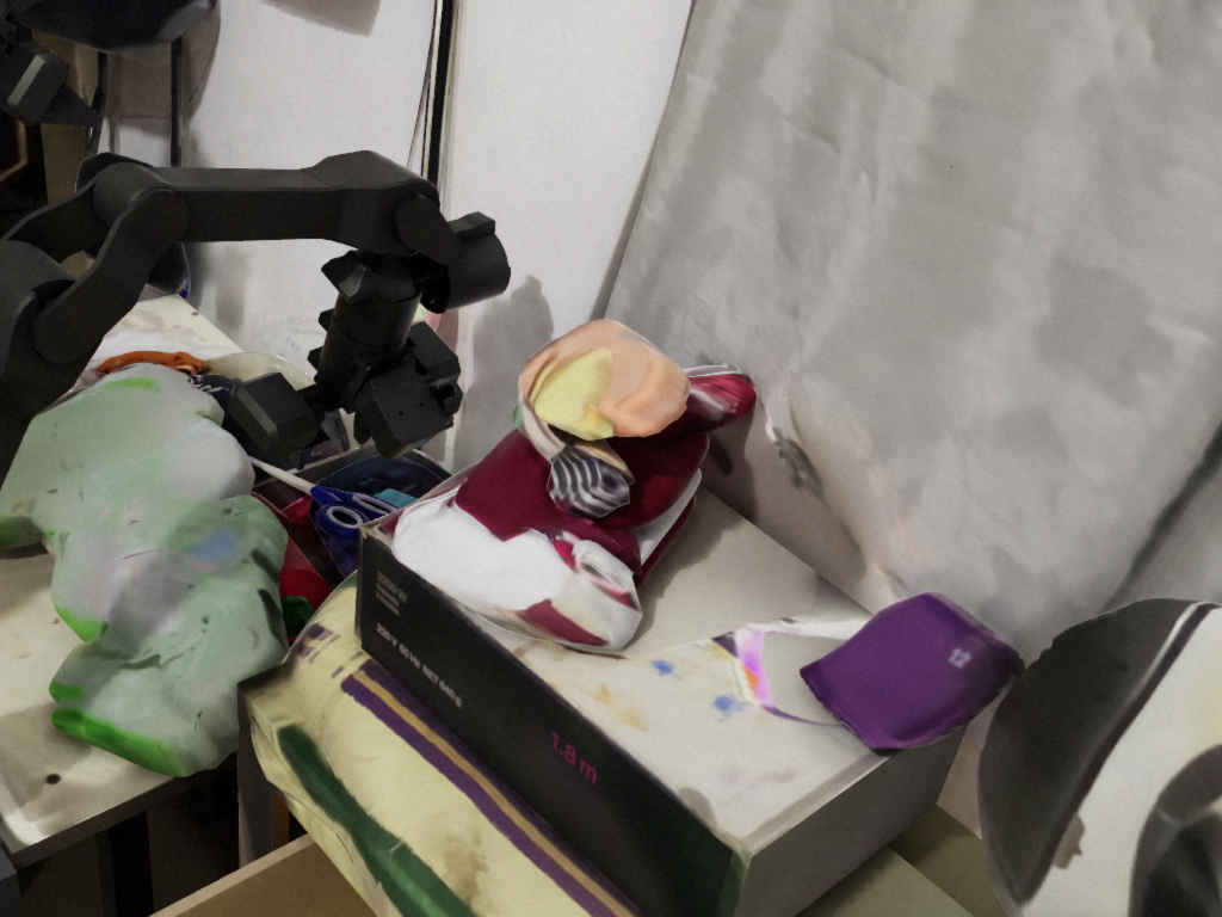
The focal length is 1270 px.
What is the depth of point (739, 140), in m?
0.846
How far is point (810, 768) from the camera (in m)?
0.718
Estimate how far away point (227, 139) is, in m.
1.388
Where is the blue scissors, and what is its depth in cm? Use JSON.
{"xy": [349, 503], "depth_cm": 109.8}
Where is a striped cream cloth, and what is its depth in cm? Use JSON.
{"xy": [480, 849], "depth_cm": 76.7}
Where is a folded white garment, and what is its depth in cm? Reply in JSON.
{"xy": [495, 588], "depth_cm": 77.2}
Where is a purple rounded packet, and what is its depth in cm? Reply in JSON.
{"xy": [888, 700], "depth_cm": 75.3}
